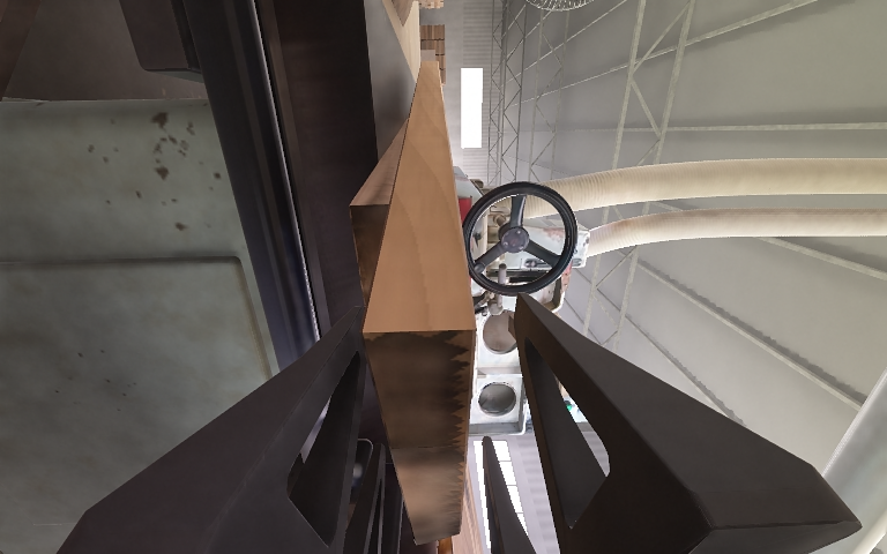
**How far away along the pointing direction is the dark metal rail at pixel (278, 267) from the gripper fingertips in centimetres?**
approximately 7.5 cm

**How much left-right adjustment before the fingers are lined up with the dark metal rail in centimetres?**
left: 9.1 cm

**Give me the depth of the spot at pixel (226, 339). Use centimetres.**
approximately 43.1 cm

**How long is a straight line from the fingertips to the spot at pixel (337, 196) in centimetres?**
approximately 14.9 cm

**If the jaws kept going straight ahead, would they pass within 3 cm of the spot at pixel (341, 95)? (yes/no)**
no

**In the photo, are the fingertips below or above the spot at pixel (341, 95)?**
below

